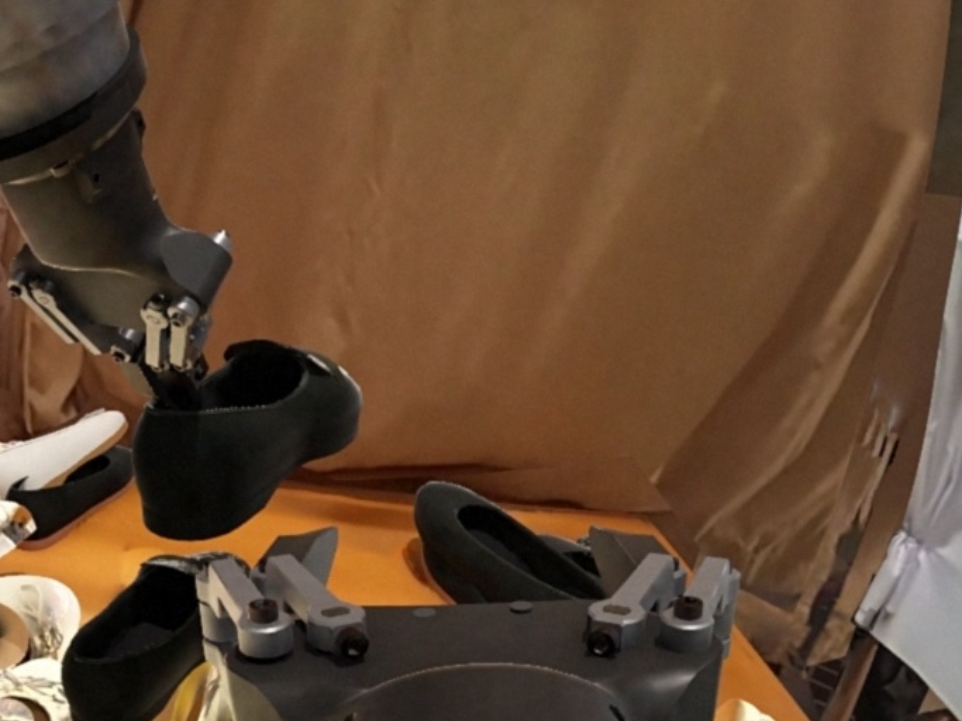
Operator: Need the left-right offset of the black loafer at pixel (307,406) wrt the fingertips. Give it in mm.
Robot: About 81 mm left, I think.
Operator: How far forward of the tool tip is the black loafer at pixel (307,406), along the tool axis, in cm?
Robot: Still 14.0 cm.
